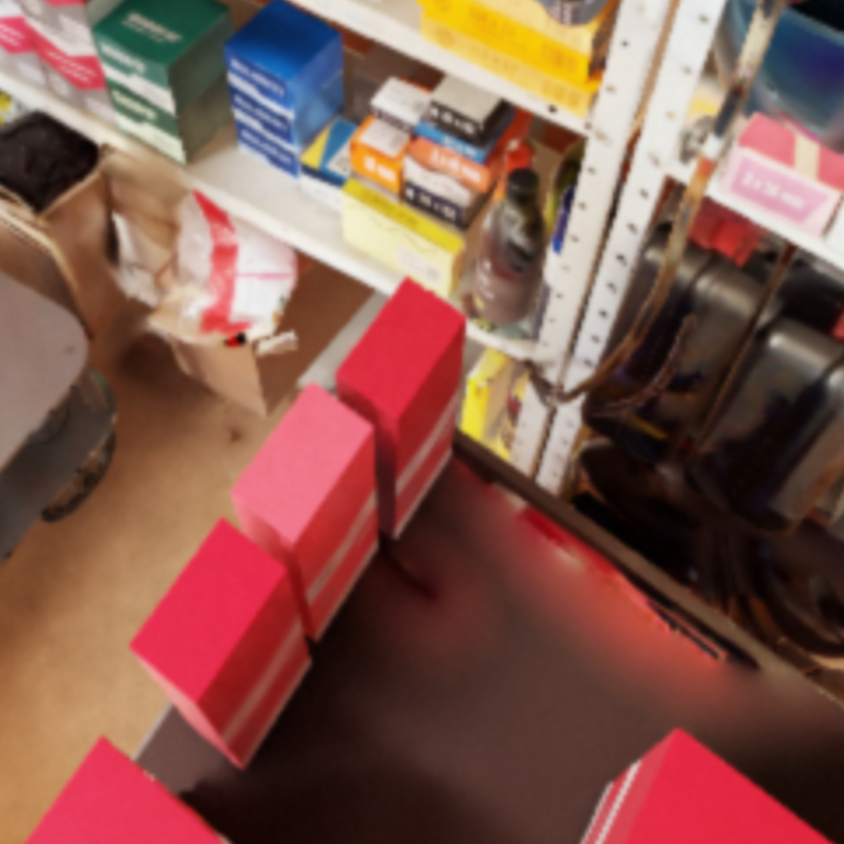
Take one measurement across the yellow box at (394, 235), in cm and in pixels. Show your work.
Real span ≈ 14.5 cm
Edge pixels: (343, 206), (458, 271)
Apparent span = √((458 − 343)² + (271 − 206)²) = 132 px
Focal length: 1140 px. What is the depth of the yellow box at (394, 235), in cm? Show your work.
Distance = focal length × real span ÷ apparent span = 1140 × 14.5 ÷ 132 = 125.2 cm
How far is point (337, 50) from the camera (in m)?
1.22
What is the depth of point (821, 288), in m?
0.92
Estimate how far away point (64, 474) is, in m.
1.44
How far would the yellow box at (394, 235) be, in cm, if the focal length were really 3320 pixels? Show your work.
Distance = focal length × real span ÷ apparent span = 3320 × 14.5 ÷ 132 = 364.7 cm
